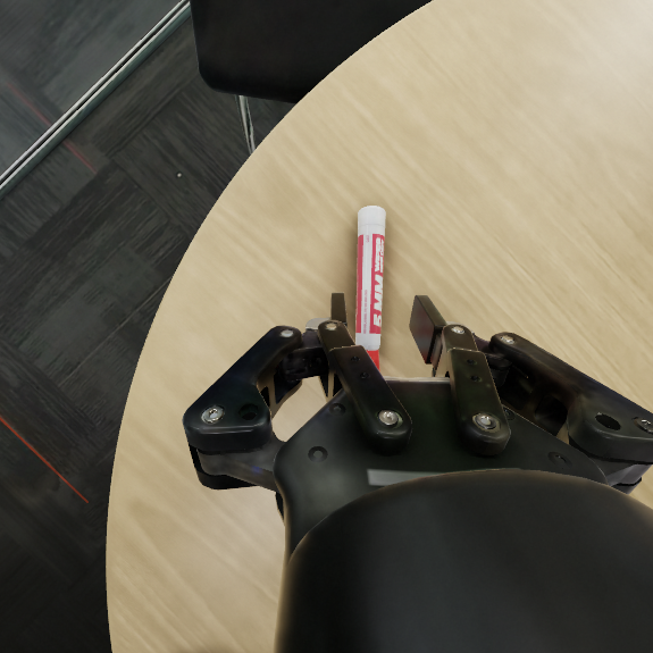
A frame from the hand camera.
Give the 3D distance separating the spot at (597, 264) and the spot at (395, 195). roughly 0.152m
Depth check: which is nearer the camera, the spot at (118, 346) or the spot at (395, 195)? the spot at (395, 195)
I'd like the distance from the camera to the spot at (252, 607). roughly 0.207m
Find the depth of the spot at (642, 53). roughly 0.214m
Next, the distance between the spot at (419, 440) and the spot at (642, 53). roughly 0.327m
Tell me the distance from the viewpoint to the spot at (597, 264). roughly 0.212m
